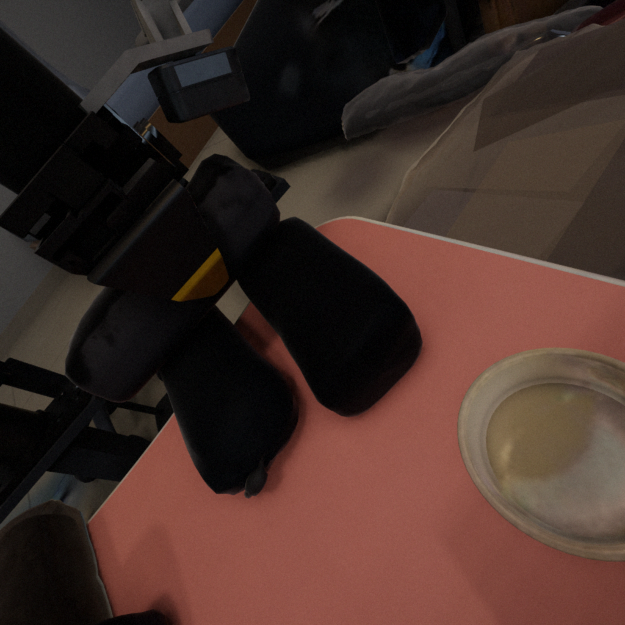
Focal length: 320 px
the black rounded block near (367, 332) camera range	138 millimetres
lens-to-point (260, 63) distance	912 millimetres
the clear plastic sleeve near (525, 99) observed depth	445 millimetres
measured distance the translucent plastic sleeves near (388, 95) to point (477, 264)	641 millimetres
